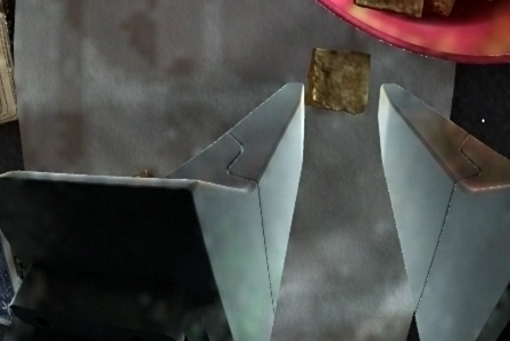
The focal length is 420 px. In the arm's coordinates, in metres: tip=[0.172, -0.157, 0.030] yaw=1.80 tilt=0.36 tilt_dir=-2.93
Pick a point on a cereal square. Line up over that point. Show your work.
Cereal square: pixel (334, 72)
Going straight down, the gripper lands at: (337, 89)
Error right in the picture ~ -0.001 m
Error up in the picture ~ 0.006 m
Picture right, in the arm's axes = (cos(yaw), sin(yaw)) = (cos(1.80), sin(1.80)) = (-0.227, 0.974)
Picture up, in the arm's axes = (-sin(yaw), cos(yaw)) = (-0.974, -0.227)
Move = error right * picture right + error up * picture up = -0.001 * (-0.227, 0.974) + 0.006 * (-0.974, -0.227) = (-0.006, -0.002) m
Goal = tip + move = (0.172, -0.157) + (-0.006, -0.002) = (0.166, -0.159) m
Length of the move = sqrt((-0.006)**2 + (-0.002)**2) = 0.006 m
Lined up to begin with (within 0.02 m)? 0.006 < 0.02, so yes
